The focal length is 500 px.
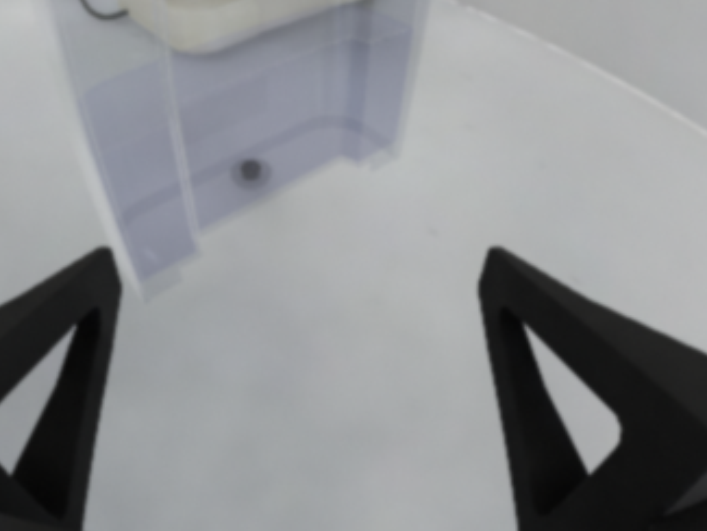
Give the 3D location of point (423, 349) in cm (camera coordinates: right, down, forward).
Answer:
(3.3, 3.9, 23.2)

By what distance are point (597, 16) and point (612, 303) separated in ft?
0.964

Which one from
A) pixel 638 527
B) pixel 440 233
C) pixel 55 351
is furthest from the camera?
pixel 440 233

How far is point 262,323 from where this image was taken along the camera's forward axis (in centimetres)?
23.3

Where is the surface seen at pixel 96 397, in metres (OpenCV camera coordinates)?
(-0.056, 0.032, 0.100)

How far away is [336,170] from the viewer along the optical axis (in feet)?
0.995

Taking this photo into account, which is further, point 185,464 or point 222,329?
point 222,329

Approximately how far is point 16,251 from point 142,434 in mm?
136

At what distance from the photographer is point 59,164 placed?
11.27 inches

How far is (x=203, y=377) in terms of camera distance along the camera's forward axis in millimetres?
212

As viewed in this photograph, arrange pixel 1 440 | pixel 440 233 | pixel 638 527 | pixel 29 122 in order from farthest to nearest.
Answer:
pixel 29 122 → pixel 440 233 → pixel 1 440 → pixel 638 527

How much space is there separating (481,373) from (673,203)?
208 mm

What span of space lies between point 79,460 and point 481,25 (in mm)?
504

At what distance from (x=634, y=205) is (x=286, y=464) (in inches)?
10.61

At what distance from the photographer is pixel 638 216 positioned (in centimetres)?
29.9

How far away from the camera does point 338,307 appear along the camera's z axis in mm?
242

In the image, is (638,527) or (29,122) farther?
(29,122)

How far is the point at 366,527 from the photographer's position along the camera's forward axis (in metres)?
0.180

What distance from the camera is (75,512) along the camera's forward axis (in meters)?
0.087

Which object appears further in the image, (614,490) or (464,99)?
(464,99)

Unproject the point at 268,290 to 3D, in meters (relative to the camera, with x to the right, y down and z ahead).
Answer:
(-0.041, 0.013, 0.245)

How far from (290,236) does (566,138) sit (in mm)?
223

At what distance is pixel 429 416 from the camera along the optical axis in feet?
0.693
